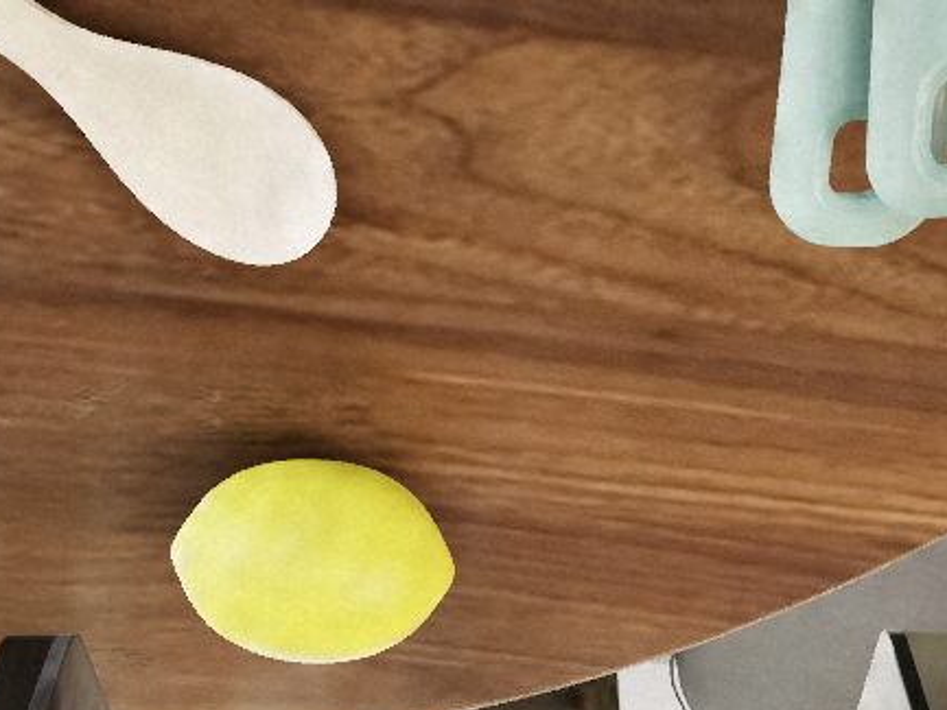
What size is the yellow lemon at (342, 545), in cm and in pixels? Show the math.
Physical size ≈ 5.4 cm
Endpoints: (201, 616), (421, 506)
Apparent size = √((421 - 201)² + (616 - 506)²) = 246 px
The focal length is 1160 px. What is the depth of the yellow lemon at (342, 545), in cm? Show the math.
Distance from the camera = focal length · physical size / apparent size = 1160 · 5.4 / 246 = 25.5 cm
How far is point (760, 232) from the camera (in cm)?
23.6
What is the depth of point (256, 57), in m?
0.214
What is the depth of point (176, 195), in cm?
22.6
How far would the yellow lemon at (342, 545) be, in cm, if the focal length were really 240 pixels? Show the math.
Distance from the camera = focal length · physical size / apparent size = 240 · 5.4 / 246 = 5.3 cm
